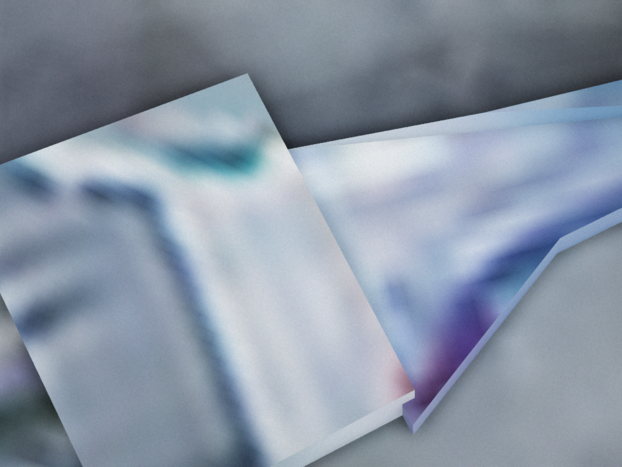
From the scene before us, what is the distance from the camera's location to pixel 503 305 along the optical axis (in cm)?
59.1

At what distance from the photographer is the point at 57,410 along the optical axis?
22.69 inches

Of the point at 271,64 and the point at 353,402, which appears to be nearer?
the point at 353,402

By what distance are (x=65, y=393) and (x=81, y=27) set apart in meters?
0.107

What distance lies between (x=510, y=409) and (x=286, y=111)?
0.096 m

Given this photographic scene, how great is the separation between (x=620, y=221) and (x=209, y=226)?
10.5 centimetres

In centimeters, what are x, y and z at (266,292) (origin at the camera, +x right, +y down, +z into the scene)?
(-1.1, 1.4, 58.2)

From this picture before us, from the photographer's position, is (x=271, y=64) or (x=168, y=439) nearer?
(x=168, y=439)

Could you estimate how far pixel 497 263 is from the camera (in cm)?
59.4

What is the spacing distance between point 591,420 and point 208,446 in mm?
96

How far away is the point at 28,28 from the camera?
0.631 m

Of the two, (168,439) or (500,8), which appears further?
(500,8)

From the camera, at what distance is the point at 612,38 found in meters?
0.623

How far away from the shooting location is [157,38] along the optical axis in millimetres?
629

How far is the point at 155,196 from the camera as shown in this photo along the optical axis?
0.587m

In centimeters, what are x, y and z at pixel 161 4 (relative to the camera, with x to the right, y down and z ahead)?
(-3.9, -6.0, 63.1)

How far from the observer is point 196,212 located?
1.925 ft

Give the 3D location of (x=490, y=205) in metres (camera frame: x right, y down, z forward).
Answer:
(0.044, -0.007, 0.597)

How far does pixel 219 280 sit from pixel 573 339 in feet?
0.298

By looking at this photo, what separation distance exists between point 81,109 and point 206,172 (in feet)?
0.165

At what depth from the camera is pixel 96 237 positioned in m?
0.581
